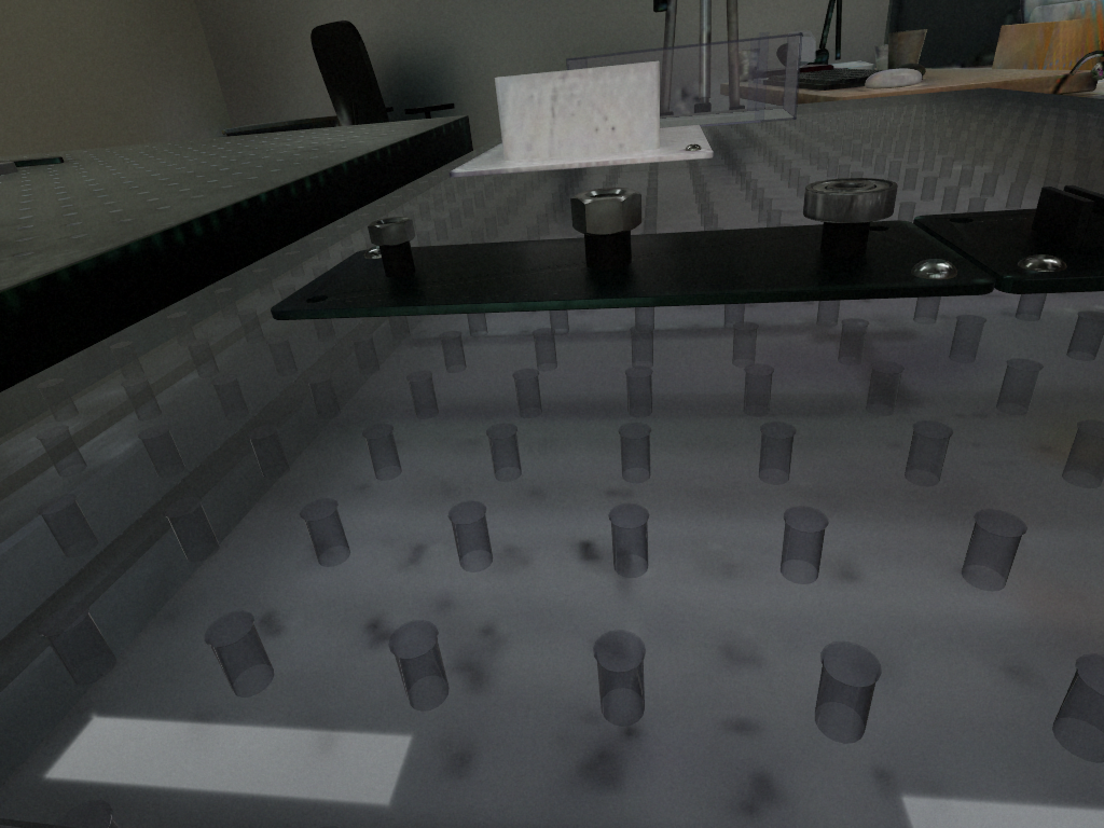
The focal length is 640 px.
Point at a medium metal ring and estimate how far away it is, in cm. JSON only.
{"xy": [619, 212], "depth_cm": 18.6}
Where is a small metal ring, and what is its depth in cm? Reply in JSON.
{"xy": [403, 228], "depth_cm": 20.3}
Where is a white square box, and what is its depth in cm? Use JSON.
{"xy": [540, 123], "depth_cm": 43.6}
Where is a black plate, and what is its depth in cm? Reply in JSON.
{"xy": [882, 264], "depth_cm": 17.7}
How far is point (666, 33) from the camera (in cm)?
129.1
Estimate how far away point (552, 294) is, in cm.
18.0
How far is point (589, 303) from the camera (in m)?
0.175
